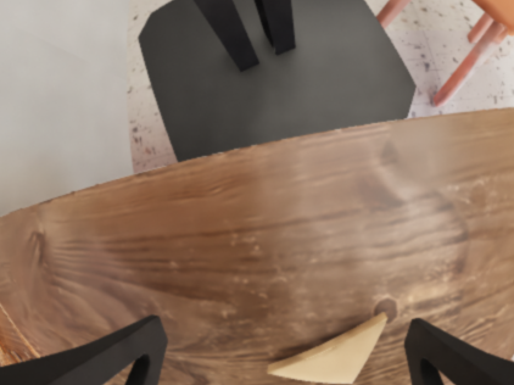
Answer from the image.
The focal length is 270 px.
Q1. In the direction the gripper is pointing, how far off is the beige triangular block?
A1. 1.9 centimetres.

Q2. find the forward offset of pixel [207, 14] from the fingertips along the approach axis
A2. 33.2 centimetres.

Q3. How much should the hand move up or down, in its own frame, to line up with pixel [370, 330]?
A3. 1.8 centimetres down.

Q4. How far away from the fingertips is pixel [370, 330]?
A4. 4.7 centimetres.

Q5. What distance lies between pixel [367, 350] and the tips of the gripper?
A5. 5.2 centimetres.

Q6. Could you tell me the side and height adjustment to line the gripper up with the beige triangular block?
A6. 3.3 centimetres right; 2.5 centimetres down.

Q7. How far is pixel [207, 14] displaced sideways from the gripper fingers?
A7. 13.0 centimetres left.

